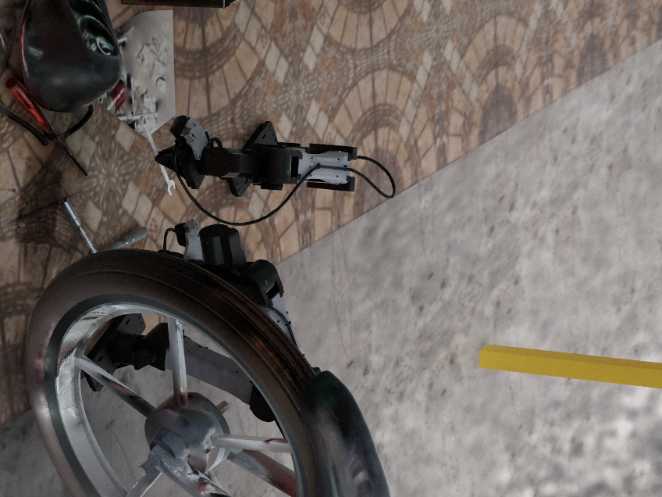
**Question:** What's the range from the camera to the black headlight located at (69, 24)? Roughly is fine. Say it as you would aloud.
**Answer:** three hundred thirty-nine centimetres

**Question:** I want to know how far the red handled screwdriver located at (32, 105) is from the camera. Roughly is fine. Say it as you would aloud.
**Answer:** three hundred forty-three centimetres

**Question:** Could you estimate how far the surface at (221, 336) is from the camera? Roughly is fine. Say it as you would aloud.
**Answer:** three hundred eleven centimetres

**Question:** which is nearer, the surface at (181, 152) or the surface at (357, 434)
**Answer:** the surface at (357, 434)

